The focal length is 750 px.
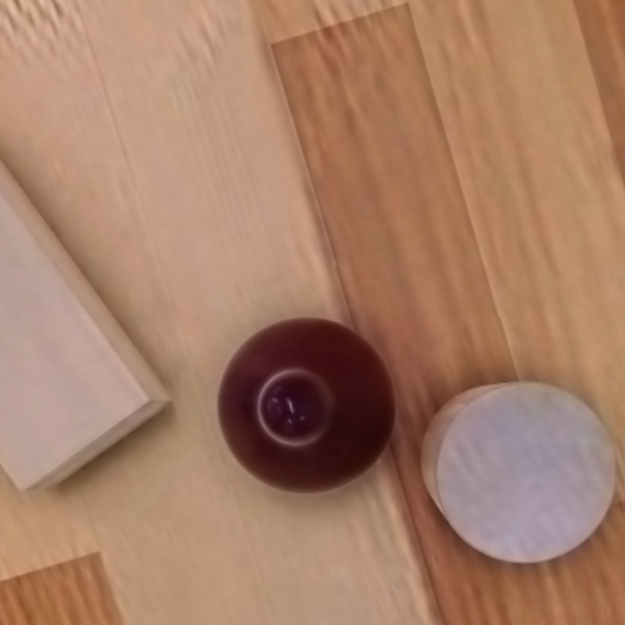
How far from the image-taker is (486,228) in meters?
0.149

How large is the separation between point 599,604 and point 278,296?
8.9cm

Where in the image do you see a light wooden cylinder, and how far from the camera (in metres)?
(535, 455), 0.114 metres

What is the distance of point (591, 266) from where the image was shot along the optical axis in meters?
0.147

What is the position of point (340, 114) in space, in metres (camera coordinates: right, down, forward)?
(0.006, -0.037, 0.154)

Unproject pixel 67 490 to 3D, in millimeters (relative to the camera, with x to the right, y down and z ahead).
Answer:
(-48, 36, 149)

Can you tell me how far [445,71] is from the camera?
0.153 meters

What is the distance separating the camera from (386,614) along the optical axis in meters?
0.141

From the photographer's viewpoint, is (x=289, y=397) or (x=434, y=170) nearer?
(x=289, y=397)

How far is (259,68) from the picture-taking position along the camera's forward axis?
0.511ft

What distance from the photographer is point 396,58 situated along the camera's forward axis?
15.4cm

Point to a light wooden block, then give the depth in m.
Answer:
[35,328], 0.137 m

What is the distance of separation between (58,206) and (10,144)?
0.58 inches

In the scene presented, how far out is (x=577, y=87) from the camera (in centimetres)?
15.1

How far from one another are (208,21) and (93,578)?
0.111 meters

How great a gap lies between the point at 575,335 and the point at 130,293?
3.46 inches

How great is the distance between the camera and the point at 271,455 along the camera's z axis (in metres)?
0.119
